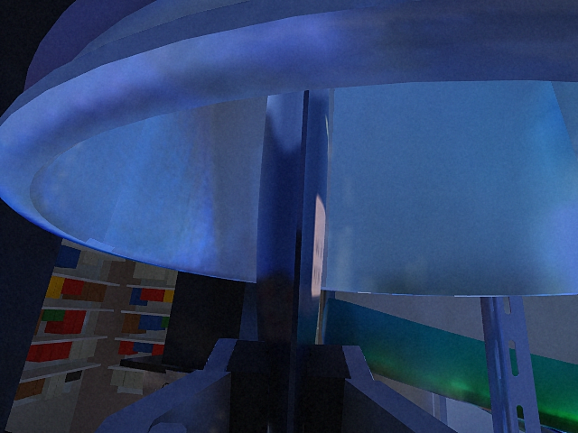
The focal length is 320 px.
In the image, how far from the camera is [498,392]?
0.819 feet

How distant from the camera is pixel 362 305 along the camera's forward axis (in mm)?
342

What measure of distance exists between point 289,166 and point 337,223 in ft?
0.57

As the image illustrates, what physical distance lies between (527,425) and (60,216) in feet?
1.14

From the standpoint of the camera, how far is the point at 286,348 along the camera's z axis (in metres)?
0.07

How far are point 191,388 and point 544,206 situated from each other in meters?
0.19

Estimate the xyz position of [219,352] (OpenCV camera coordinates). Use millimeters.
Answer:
(-17, 33, 76)

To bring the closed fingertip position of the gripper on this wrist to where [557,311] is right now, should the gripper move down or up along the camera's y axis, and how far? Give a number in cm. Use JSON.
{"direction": "down", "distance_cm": 5.6}

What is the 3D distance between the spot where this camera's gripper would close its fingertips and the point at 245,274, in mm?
137

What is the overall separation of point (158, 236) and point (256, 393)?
125mm

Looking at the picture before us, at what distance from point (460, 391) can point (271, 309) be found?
1.042 feet

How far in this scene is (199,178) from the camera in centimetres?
20.2

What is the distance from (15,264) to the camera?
0.21 metres

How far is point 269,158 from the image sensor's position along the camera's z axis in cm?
9.6

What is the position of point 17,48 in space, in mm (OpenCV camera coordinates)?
(-187, -116, 218)

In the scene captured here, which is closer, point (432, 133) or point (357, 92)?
point (432, 133)

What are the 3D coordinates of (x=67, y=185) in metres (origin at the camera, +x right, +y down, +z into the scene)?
(-0.069, -0.010, 0.098)

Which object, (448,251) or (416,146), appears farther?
(416,146)

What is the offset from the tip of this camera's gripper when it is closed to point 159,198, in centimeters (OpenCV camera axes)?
(-7.0, -5.1, 8.4)

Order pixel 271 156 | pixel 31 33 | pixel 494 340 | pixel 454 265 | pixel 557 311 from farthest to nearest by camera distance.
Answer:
1. pixel 557 311
2. pixel 494 340
3. pixel 31 33
4. pixel 454 265
5. pixel 271 156

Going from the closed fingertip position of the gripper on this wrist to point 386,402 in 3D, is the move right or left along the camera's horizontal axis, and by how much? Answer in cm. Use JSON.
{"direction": "right", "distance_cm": 1.9}

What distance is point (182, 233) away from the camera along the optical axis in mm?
190

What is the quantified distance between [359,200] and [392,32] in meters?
0.23

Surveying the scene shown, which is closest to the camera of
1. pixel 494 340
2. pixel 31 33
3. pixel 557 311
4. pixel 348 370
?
pixel 348 370

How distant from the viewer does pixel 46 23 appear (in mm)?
237

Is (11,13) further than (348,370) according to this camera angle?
Yes

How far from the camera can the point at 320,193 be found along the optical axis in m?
0.09
